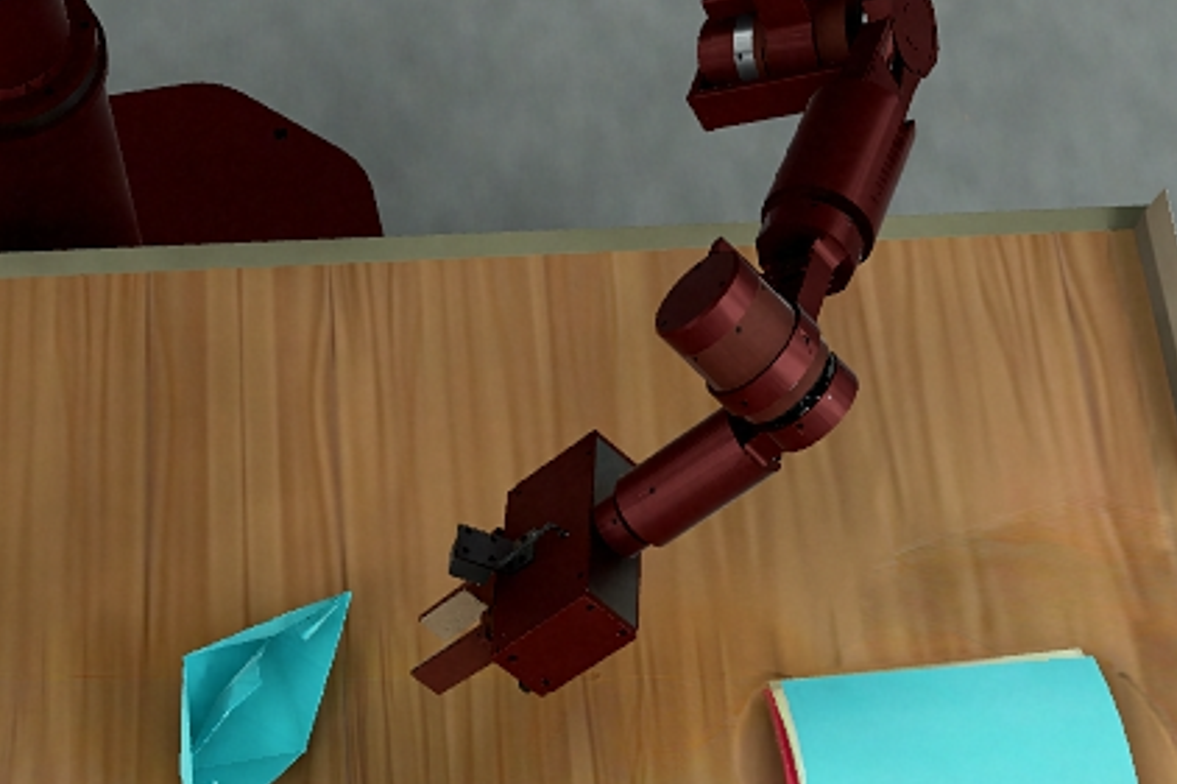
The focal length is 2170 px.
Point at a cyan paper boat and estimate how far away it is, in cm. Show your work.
Position in the image: (269, 726)
Edges: (181, 690), (311, 730)
Span in pixels = √((311 − 181)² + (730 − 690)²) = 136 px
Physical span ≈ 8.6 cm
Distance = focal length × physical span ÷ span in pixels = 2170 × 8.6 ÷ 136 = 137.2 cm
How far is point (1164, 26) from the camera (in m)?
2.528
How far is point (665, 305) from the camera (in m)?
1.152
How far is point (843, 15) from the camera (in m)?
1.309
